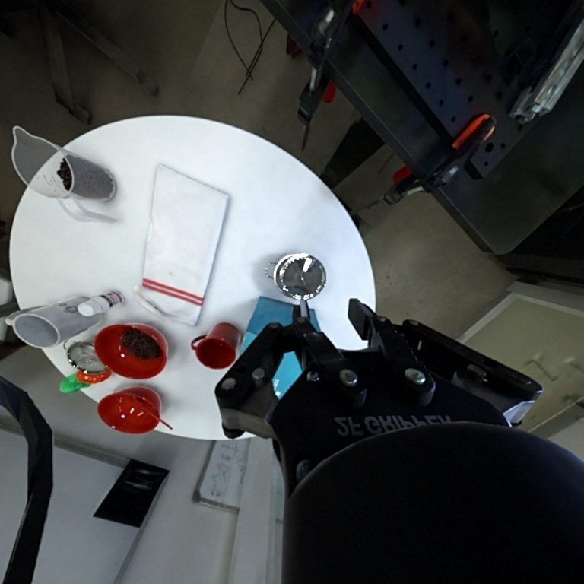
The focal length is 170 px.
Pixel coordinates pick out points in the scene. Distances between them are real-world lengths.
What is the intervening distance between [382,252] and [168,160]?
3.855 feet

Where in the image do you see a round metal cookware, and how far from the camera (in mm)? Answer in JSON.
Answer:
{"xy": [301, 268], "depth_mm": 359}

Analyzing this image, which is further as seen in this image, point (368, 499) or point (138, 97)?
point (138, 97)

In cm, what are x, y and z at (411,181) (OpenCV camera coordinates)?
(19.1, -17.7, 27.9)

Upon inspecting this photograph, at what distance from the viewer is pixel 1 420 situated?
0.79m

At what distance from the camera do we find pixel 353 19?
0.624 feet

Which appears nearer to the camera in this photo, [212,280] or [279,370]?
[279,370]

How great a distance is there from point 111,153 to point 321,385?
54.2cm

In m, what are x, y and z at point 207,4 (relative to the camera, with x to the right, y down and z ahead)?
(-0.369, -1.263, 0.764)

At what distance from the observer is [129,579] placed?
70.0 centimetres

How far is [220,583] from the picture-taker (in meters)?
0.81

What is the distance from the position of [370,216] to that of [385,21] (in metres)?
0.99

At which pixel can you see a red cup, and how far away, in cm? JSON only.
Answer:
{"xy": [207, 353], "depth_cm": 43.7}

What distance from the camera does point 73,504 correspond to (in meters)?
0.75

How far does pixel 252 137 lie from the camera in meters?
0.34

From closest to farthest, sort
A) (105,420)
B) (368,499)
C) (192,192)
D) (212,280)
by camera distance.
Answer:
1. (368,499)
2. (192,192)
3. (212,280)
4. (105,420)

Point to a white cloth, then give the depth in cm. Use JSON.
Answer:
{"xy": [200, 210], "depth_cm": 37.0}

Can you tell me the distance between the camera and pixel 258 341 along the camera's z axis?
0.329 feet

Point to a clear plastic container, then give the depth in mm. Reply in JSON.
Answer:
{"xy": [100, 185], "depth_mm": 322}

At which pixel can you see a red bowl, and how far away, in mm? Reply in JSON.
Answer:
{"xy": [116, 411], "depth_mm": 517}

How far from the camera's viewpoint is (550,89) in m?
0.20

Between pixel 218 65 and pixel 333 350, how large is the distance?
4.548 feet
